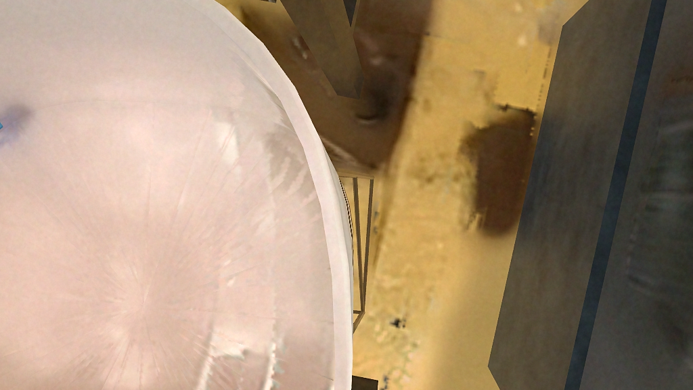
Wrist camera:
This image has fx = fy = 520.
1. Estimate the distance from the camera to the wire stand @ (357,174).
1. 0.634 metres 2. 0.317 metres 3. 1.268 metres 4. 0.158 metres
1. 0.634 metres
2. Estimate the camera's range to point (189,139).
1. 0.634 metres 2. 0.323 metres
2. 0.323 metres
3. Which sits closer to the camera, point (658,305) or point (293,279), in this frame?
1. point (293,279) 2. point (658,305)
1. point (293,279)
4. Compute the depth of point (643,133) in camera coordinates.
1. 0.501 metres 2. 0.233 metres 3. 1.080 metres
1. 0.501 metres
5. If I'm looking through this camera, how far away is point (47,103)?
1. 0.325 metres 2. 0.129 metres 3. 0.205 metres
1. 0.325 metres
